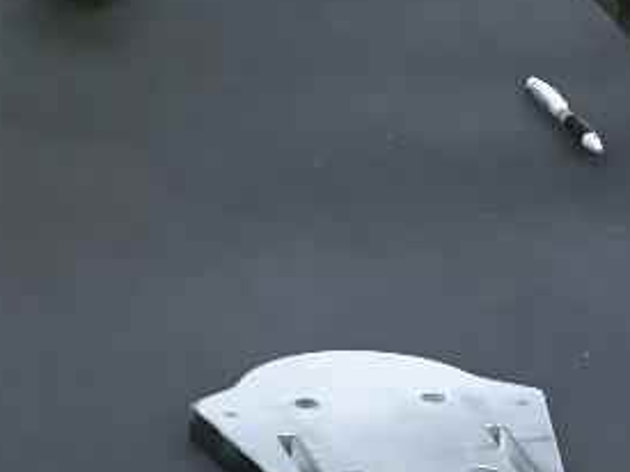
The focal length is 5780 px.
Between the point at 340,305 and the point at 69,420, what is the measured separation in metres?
0.240

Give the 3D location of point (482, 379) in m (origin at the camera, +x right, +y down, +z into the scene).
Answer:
(0.090, 0.077, 3.103)

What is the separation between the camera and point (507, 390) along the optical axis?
3.090 meters

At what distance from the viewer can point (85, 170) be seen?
11.263 feet

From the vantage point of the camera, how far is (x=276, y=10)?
12.280ft

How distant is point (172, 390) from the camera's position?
3.113 m

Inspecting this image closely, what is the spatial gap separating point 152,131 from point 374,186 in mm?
154

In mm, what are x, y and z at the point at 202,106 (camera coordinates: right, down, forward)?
(-69, -80, 3555)

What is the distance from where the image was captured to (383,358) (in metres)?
3.123

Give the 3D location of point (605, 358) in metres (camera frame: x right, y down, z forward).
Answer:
(0.161, 0.068, 3.196)

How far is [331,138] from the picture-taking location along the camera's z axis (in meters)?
3.513

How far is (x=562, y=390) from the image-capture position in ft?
10.324

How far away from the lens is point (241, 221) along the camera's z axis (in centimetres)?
336.7

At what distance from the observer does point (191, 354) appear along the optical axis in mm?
3165

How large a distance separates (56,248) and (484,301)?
249 mm
